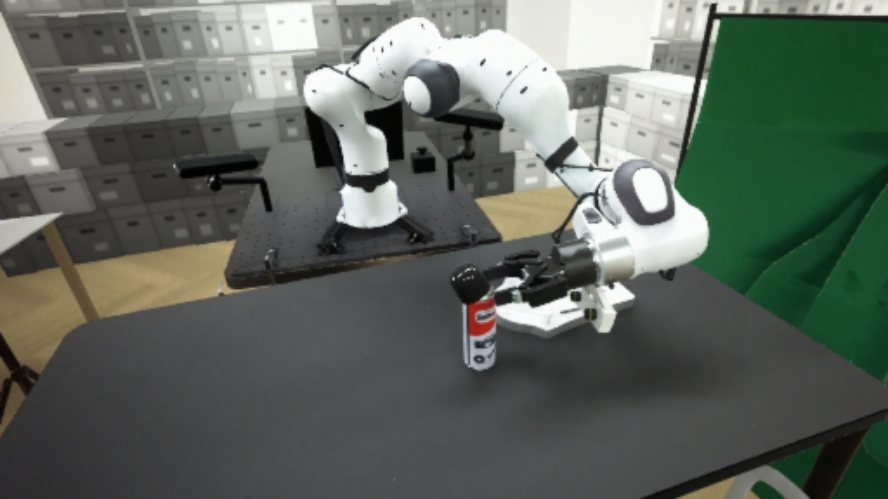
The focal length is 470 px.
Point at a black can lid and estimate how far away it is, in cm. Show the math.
Pixel: (465, 274)
Opposite edges: (457, 266), (480, 299)
Size in pixels = sqrt((480 - 457)**2 + (299 - 266)**2) = 40 px
True size ~ 6.1 cm
Distance = focal length * true size / size in pixels = 470 * 6.1 / 40 = 71.7 cm
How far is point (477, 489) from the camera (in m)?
0.595
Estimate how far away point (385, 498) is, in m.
0.590
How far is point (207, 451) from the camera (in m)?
0.663
